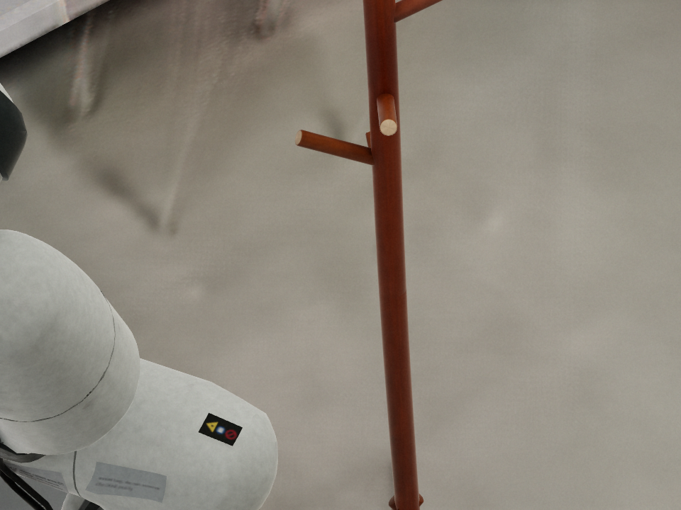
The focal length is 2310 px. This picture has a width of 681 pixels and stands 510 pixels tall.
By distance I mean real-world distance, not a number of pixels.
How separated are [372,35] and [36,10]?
148.7 centimetres

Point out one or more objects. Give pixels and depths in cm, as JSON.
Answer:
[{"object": "brown wooden coat rack", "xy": [391, 195], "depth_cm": 253.6}]

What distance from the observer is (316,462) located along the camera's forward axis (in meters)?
3.39

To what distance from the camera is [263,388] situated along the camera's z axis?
3.48 m

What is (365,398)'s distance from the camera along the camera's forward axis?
11.348 ft

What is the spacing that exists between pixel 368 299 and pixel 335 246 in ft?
0.39

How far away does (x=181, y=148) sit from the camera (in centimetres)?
378.6

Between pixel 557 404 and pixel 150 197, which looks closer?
pixel 557 404

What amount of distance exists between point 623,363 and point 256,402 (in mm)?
557

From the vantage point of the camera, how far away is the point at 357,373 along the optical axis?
3488 millimetres

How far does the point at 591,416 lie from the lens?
11.224 ft

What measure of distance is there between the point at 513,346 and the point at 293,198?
1.497 ft

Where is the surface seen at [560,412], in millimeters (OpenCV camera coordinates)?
(326, 234, 3427)

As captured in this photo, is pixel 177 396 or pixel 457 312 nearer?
pixel 177 396

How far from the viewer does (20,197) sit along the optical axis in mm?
3735

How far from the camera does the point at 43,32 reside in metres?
3.77

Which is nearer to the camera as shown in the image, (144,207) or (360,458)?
(360,458)

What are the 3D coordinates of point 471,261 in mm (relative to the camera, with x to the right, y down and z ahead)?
(205, 9, 3613)
